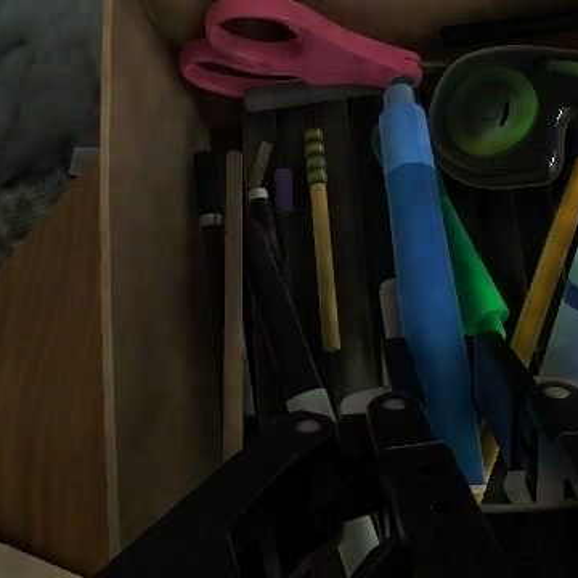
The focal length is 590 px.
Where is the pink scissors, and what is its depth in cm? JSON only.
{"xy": [325, 52], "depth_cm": 19.9}
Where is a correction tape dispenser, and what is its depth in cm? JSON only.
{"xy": [472, 129], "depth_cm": 20.1}
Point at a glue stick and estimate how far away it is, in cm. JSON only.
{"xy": [577, 354], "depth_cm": 16.2}
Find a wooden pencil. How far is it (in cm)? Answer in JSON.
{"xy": [232, 344], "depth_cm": 17.8}
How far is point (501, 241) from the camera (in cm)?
21.6
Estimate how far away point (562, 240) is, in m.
0.182
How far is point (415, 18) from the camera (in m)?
0.212
